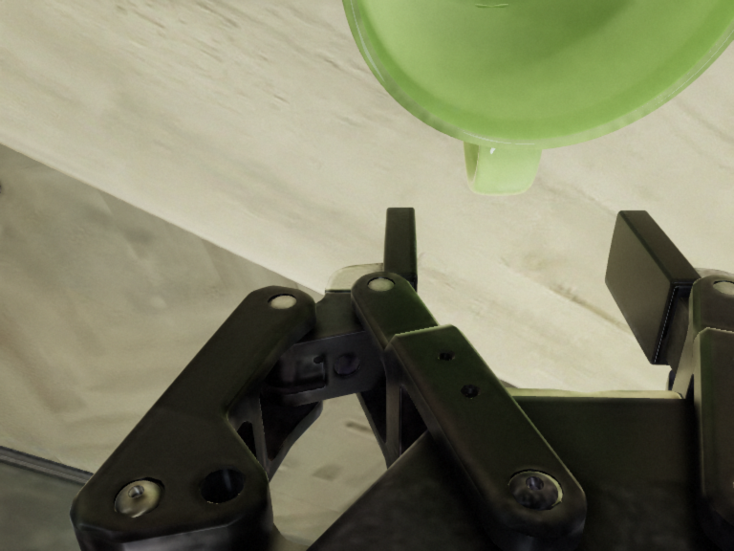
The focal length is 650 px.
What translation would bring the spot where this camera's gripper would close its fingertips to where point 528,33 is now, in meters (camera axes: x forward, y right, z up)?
(0.020, 0.010, 0.061)

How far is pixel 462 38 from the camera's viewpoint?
7.32 inches

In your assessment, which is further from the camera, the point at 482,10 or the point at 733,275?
the point at 482,10

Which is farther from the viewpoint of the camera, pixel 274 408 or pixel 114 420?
pixel 114 420

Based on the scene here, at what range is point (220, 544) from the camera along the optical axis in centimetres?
7.9

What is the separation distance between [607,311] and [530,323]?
39 millimetres

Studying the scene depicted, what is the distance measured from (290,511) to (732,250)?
6.151ft

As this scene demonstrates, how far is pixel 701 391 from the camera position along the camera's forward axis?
0.299ft

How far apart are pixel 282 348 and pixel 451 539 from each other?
47 mm

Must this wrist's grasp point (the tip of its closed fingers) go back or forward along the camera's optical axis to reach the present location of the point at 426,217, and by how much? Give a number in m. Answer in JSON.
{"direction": "forward", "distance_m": 0.120}

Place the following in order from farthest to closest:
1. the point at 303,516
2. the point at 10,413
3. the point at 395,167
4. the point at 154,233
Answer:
the point at 303,516, the point at 10,413, the point at 154,233, the point at 395,167

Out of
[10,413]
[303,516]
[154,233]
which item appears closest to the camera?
[154,233]

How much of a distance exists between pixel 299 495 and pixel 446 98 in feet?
6.144

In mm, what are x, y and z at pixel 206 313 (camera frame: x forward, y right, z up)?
(1365, -338, -80)

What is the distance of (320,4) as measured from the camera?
0.742 ft

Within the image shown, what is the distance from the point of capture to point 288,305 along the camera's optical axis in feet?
0.390

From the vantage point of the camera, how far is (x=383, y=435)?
121 millimetres

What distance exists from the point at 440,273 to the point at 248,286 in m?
1.029

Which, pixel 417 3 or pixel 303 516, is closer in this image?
pixel 417 3

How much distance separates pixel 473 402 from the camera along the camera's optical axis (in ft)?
0.289

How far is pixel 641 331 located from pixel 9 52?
238 millimetres

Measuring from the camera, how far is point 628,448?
0.292ft

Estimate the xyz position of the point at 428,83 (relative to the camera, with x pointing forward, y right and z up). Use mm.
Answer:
(154, 15, 46)

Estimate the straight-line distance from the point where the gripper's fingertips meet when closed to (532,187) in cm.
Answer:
11.6

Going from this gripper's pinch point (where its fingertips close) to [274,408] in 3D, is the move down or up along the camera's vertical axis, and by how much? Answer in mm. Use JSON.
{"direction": "down", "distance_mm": 36}

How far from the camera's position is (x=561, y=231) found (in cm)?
29.5

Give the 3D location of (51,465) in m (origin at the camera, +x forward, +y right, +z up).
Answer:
(1.794, -0.877, -0.527)
